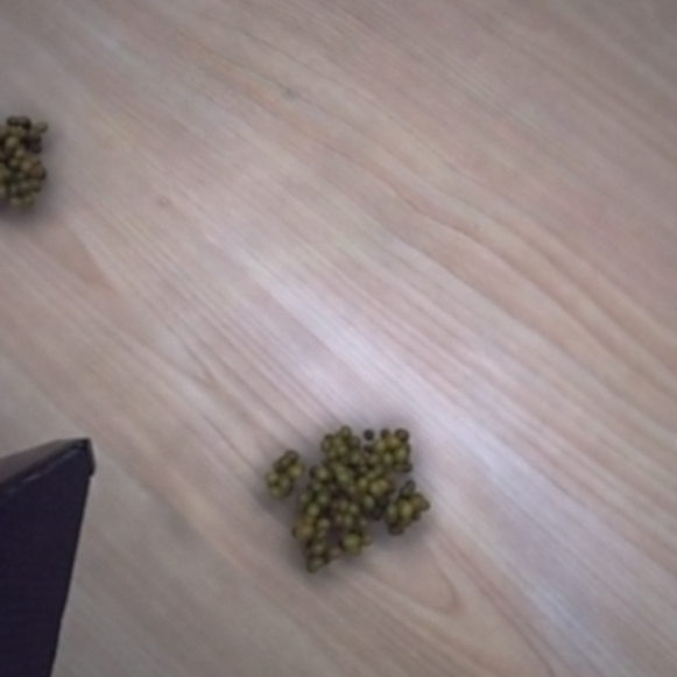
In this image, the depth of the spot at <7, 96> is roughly 26.9 cm.
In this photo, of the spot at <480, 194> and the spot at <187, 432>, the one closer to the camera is the spot at <187, 432>.
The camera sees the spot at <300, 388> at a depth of 24.9 cm.
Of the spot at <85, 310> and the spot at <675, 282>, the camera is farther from the spot at <675, 282>.
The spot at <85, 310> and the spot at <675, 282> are 22.6 cm apart.
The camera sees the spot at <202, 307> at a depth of 25.3 cm.
